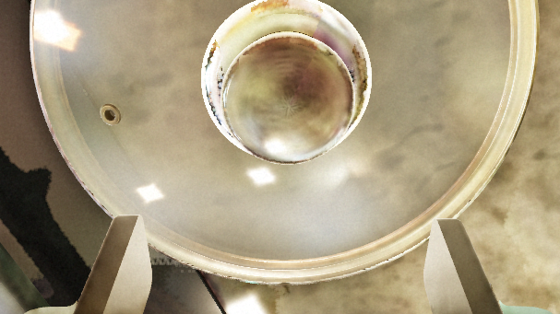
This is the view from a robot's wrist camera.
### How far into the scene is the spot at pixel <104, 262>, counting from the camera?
I'd say 11.8 cm.

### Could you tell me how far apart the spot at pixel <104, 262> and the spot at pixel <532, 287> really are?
Straight line: 21.7 cm.

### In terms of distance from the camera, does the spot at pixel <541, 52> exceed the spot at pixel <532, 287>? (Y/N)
N

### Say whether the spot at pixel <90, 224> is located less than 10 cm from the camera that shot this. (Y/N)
N

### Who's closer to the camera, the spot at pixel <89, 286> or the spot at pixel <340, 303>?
The spot at pixel <89, 286> is closer.

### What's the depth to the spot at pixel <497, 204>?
Looks like 24.9 cm.

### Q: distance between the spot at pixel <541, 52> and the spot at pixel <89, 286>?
Best guess: 19.2 cm.

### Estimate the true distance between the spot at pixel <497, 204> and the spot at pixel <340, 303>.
It comes to 8.6 cm.

